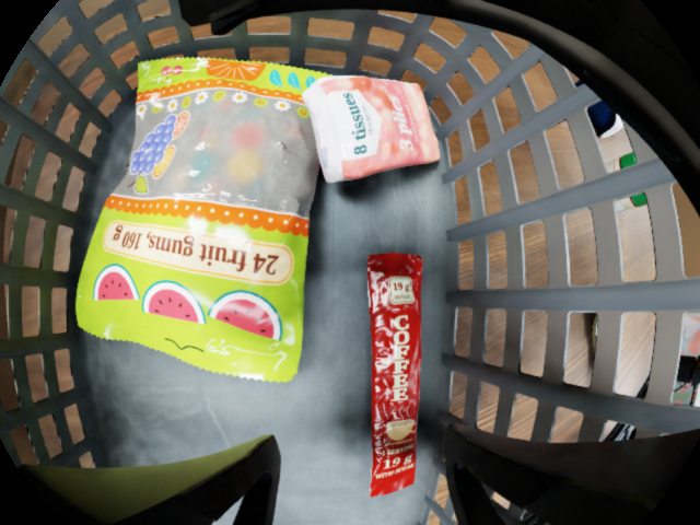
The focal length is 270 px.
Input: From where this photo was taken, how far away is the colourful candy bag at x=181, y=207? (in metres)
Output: 0.105
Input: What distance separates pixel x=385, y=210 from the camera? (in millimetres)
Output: 160
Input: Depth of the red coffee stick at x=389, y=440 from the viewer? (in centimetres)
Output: 13.0
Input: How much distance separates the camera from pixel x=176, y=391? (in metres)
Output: 0.125
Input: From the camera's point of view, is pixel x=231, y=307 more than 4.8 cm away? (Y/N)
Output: Y
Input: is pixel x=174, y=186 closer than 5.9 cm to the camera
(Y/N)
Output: N
